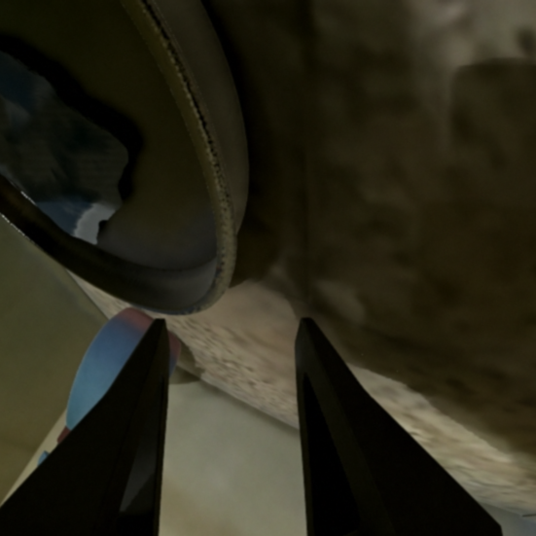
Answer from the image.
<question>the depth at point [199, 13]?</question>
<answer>Close to 7 cm.</answer>
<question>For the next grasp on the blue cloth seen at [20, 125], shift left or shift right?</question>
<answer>Pretty sure it's left.</answer>
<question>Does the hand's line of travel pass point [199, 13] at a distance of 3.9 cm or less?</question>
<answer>No</answer>
